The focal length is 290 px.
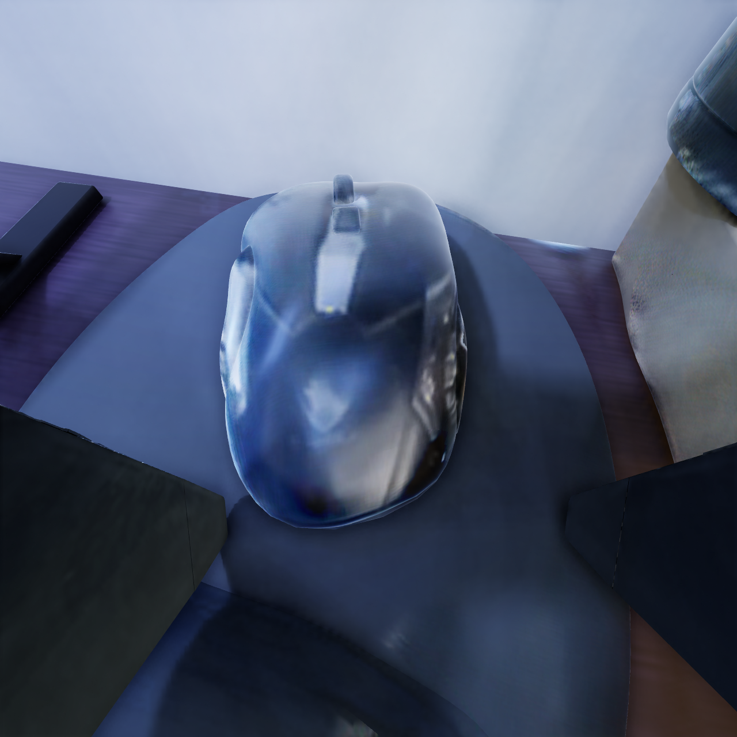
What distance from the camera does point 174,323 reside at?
10.2cm

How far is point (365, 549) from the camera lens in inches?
2.89

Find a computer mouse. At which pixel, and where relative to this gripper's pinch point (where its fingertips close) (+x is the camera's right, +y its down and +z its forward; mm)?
(315, 300), offset (-18, -45, -10)

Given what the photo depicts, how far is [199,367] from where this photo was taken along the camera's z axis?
9.5 centimetres

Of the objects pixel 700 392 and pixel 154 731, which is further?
pixel 700 392

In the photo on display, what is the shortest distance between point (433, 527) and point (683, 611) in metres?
0.04

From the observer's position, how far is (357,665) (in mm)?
62

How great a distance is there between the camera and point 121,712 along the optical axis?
1.94 inches

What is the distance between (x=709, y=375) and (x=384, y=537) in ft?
0.32

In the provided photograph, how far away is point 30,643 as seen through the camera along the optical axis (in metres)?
0.03

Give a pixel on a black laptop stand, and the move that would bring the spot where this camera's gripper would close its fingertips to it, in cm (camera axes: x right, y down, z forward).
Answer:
[21, 243], offset (-14.2, -7.9, 4.0)

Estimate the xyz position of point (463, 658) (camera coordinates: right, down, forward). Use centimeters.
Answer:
(2.2, 6.6, 6.5)

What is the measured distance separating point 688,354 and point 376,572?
0.11 meters

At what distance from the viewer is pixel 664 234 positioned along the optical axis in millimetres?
93

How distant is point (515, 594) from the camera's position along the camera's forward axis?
0.232ft

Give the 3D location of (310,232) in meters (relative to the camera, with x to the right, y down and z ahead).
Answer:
(-0.014, -0.034, 0.071)

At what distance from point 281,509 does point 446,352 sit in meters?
0.05

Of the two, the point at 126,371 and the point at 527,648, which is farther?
the point at 126,371
